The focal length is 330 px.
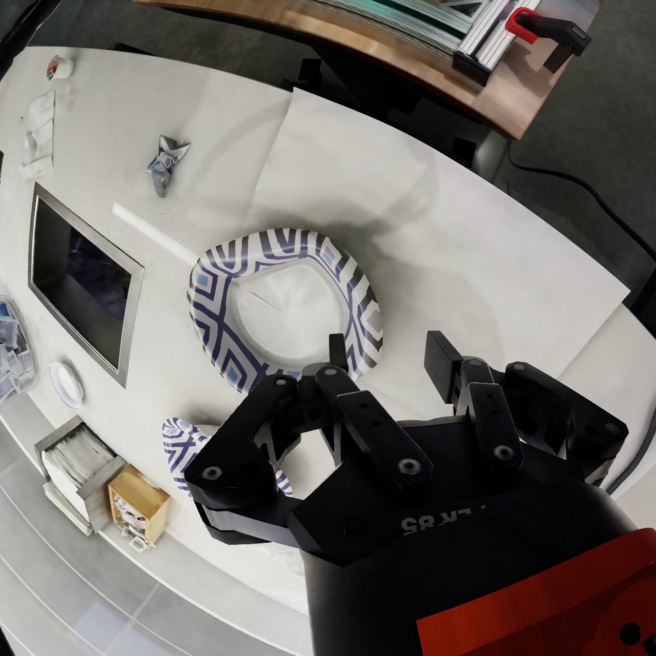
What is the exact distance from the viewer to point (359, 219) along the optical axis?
0.223 m

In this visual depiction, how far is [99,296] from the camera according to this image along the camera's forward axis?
670mm

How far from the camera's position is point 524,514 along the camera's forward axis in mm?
36

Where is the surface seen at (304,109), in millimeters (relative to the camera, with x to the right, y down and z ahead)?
(-16, -153, 198)

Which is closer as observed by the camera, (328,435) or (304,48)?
(328,435)

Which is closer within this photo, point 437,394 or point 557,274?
point 557,274

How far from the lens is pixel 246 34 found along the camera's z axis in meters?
0.892

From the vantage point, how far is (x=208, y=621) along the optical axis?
432mm

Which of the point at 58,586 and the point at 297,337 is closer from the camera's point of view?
the point at 297,337

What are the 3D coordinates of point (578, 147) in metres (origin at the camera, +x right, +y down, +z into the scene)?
(0.802, -0.577, 0.741)

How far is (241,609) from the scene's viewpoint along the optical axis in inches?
18.65

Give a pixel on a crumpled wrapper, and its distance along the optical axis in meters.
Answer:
(159, 166), 0.245 meters

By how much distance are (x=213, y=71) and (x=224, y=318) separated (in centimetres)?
21.8

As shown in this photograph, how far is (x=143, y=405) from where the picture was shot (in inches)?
15.12

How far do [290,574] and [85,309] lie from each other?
54.4 centimetres

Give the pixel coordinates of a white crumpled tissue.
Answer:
(37, 126)

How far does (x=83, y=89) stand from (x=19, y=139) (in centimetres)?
21.5

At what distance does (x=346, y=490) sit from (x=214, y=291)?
221 mm

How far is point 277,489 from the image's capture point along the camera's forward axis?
78mm
